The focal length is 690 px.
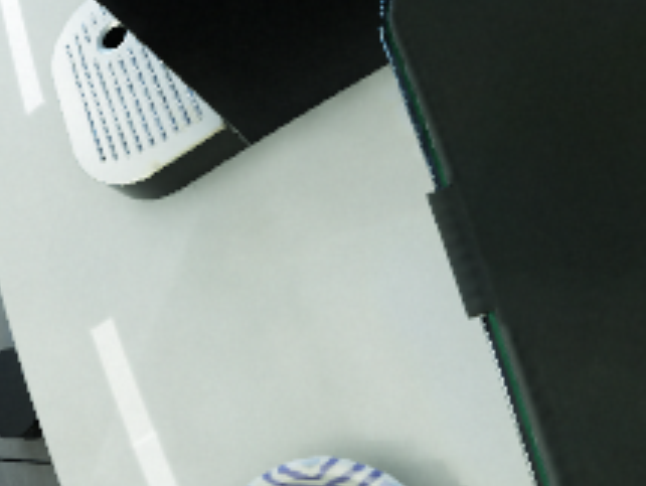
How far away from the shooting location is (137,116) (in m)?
0.500

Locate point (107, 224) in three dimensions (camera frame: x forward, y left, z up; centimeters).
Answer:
(53.3, 17.1, 1.5)

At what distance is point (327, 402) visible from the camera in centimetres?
43.6

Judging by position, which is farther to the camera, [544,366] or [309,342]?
[309,342]

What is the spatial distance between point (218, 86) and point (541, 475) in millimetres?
322

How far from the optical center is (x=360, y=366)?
0.436 meters

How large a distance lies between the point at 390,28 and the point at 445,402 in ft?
0.815

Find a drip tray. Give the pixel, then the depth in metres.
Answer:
(200,161), 0.495 metres

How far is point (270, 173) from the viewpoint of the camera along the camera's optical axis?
49.6 cm

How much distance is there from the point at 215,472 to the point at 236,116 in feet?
0.794

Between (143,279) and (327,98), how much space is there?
0.624 feet

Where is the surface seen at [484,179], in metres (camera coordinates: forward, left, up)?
(0.215, -0.051, 0.020)

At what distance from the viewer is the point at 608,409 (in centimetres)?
18.4

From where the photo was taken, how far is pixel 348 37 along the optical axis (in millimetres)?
443

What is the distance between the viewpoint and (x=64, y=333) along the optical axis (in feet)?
1.701

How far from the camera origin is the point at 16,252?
1.834 ft
